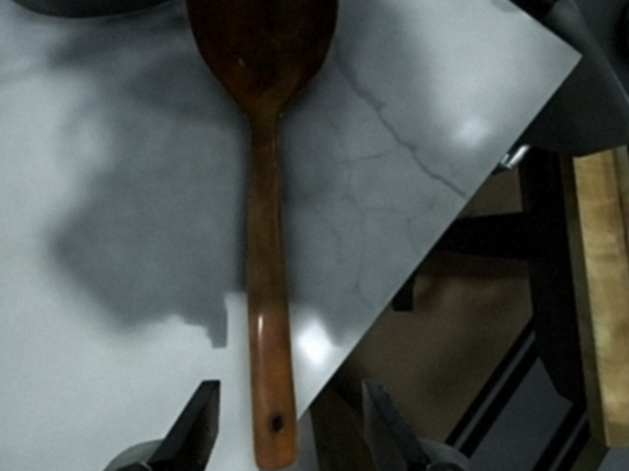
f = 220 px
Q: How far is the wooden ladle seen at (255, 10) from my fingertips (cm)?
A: 20.7 centimetres
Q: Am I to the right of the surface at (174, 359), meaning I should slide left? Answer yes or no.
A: Yes
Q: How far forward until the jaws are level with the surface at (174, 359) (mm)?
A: 32 millimetres
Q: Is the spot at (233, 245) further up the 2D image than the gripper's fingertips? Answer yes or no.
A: Yes
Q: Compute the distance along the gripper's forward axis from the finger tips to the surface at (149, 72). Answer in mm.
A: 31 millimetres
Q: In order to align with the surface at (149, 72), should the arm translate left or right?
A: Left
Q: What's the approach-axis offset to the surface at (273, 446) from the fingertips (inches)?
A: 1.0 inches
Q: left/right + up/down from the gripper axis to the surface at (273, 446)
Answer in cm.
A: 0.9 centimetres to the left, 3.8 centimetres down
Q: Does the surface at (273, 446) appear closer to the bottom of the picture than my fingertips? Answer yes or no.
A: Yes
